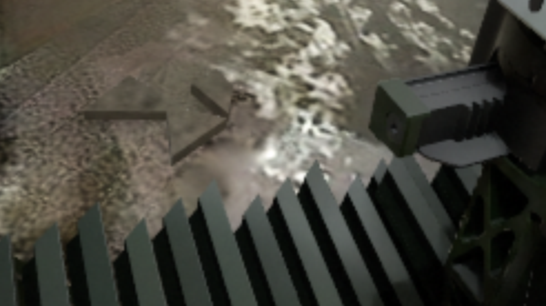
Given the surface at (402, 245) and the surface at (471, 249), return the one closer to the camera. The surface at (471, 249).
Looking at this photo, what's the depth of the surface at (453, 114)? Approximately 118 millimeters.
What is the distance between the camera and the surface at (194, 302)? Approximately 199 millimeters.
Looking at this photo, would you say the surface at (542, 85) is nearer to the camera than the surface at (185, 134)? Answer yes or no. Yes.
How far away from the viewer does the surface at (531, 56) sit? Approximately 108 millimeters.
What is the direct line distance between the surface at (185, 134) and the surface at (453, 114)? Approximately 144 millimeters.
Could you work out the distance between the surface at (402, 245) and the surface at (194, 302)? Approximately 76 millimeters.
